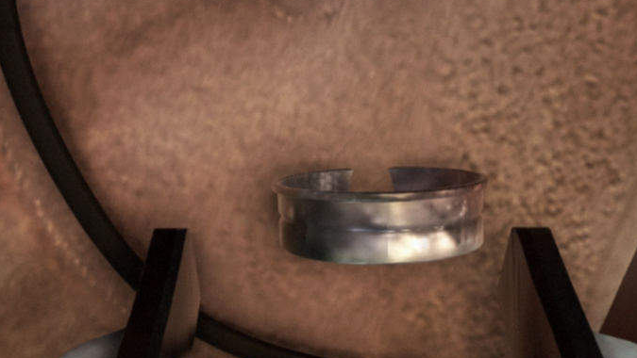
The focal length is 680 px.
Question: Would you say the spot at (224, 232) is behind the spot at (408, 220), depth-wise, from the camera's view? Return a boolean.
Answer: true

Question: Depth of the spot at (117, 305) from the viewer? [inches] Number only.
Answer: 6.6

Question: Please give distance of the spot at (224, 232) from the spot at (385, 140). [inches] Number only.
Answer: 1.8

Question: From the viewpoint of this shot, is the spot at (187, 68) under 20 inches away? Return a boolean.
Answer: true

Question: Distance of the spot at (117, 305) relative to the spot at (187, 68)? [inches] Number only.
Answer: 2.4

